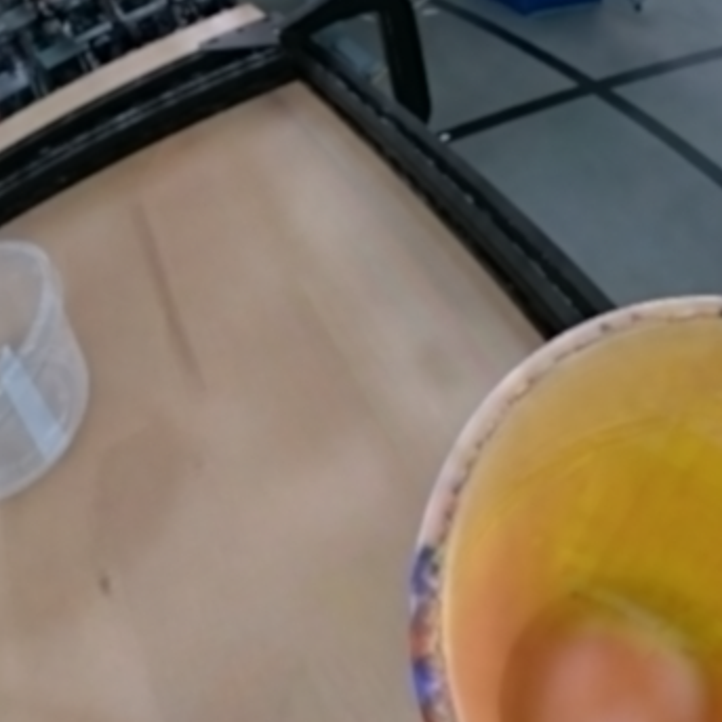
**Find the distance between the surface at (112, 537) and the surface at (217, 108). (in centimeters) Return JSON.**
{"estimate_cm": 26.6}

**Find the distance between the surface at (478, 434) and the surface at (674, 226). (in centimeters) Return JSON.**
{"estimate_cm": 155.1}

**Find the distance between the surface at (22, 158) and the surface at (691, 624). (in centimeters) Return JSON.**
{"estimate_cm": 44.2}

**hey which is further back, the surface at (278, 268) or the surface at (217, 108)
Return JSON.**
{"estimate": "surface at (217, 108)"}

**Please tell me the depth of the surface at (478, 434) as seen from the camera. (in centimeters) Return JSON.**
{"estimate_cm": 8.0}

